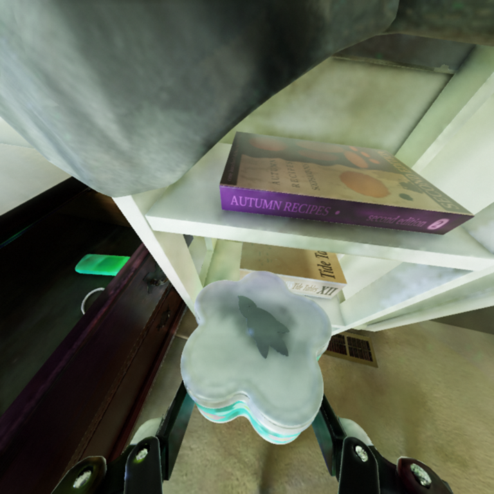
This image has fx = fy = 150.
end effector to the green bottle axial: 14.3 centimeters
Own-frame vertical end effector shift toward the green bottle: up
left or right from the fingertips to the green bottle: left
